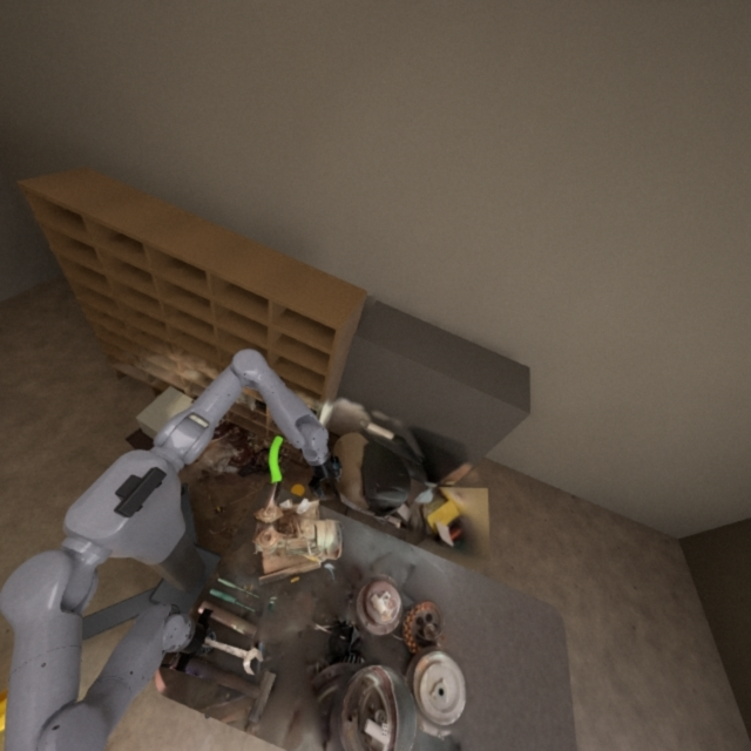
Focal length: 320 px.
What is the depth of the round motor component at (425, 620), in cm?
119.0
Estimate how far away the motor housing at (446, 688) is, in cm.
110.4
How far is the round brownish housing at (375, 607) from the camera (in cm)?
114.1
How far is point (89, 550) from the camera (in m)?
0.697
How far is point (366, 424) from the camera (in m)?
1.797
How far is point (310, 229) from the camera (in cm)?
183.0
